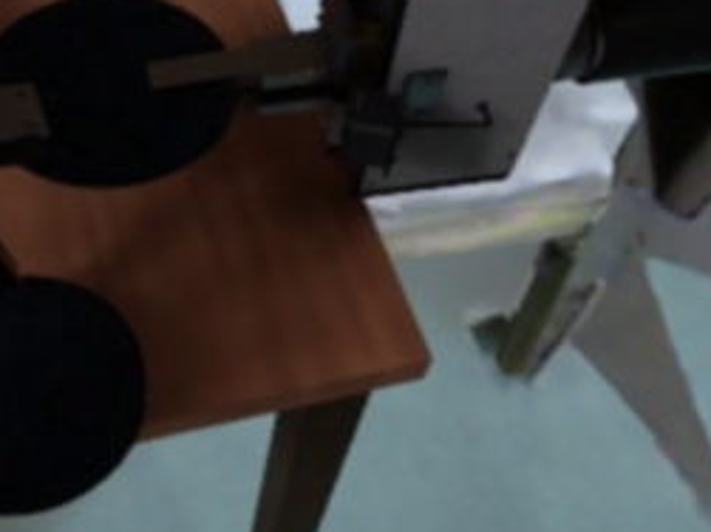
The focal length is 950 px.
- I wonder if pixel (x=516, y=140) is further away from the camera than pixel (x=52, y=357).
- Yes
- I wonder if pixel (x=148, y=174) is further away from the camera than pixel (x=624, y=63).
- No
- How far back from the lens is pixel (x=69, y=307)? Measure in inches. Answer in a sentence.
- Looking through the camera, pixel (x=69, y=307) is about 17.0 in away.
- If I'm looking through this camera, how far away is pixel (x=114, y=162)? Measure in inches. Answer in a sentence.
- Seen from the camera, pixel (x=114, y=162) lies at a depth of 15.0 in.
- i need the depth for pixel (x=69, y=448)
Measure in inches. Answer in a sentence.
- The distance from the camera to pixel (x=69, y=448) is 15.4 in.
